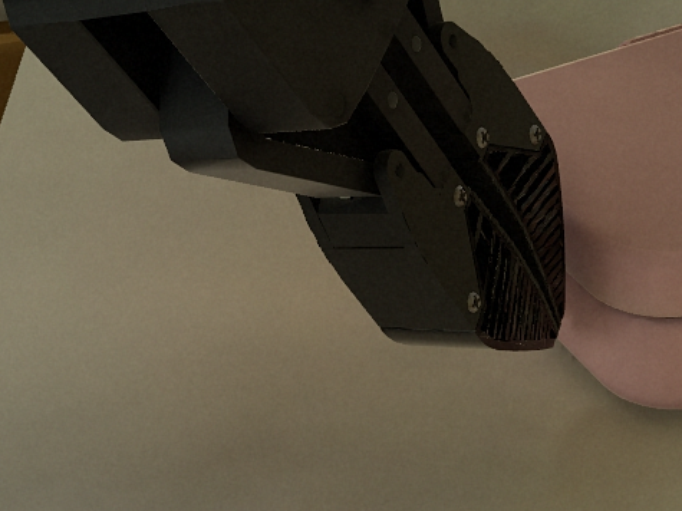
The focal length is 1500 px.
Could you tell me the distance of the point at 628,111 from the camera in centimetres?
42.4

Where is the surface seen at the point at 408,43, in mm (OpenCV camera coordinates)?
(14, -45, 320)

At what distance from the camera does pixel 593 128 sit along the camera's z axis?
417mm

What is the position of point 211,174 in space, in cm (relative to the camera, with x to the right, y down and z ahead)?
(-2.6, -1.6, 29.8)

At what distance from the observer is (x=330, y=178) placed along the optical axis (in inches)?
12.02

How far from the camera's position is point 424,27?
0.335 metres

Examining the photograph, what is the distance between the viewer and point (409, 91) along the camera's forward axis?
33.2 centimetres

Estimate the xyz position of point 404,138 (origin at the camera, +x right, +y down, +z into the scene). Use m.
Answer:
(0.013, -0.025, 0.319)

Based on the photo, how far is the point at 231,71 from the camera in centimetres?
26.8

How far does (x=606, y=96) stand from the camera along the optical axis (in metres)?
0.432

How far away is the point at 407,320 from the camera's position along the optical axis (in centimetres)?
35.0

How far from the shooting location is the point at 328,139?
31.2 centimetres
